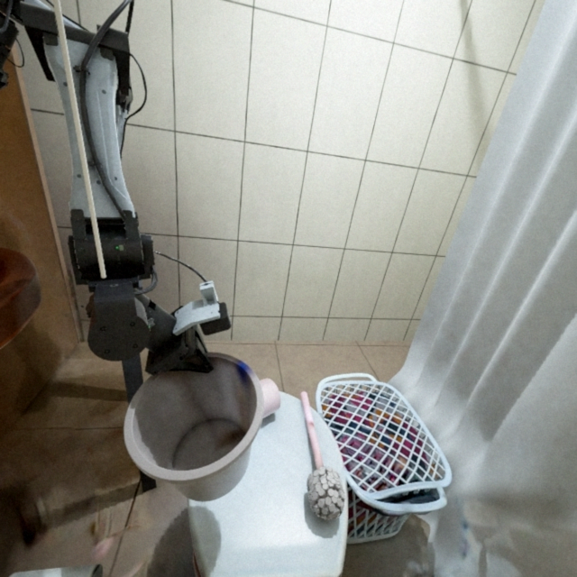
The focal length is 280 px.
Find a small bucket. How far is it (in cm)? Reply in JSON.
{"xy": [162, 425], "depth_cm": 45.5}
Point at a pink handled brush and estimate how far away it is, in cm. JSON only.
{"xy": [326, 495], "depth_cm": 56.8}
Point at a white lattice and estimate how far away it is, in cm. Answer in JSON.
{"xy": [409, 508], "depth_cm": 69.2}
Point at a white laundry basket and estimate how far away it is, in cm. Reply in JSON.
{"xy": [369, 536], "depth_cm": 87.9}
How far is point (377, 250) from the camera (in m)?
1.64
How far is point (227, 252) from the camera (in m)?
1.49
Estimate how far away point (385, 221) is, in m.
1.57
